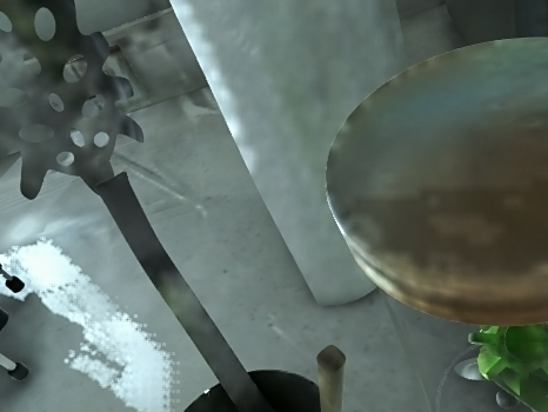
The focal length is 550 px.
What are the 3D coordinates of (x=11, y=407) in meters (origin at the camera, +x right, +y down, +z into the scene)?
(-0.221, 0.174, 0.479)

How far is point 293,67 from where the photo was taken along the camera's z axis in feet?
1.059

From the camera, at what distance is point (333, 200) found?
0.187m

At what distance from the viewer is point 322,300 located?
0.429 meters

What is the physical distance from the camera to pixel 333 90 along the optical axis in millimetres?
336

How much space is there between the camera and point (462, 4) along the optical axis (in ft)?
1.855

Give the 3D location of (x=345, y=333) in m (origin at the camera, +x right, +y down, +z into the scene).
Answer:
(0.056, 0.098, 0.405)

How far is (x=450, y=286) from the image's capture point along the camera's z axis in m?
0.151

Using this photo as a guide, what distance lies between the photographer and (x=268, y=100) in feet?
1.106

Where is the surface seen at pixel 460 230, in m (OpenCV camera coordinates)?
(0.056, 0.007, 0.158)

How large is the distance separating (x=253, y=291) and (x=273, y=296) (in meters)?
0.021

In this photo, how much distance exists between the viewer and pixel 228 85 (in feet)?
1.142

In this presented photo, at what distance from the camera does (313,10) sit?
30.7 centimetres
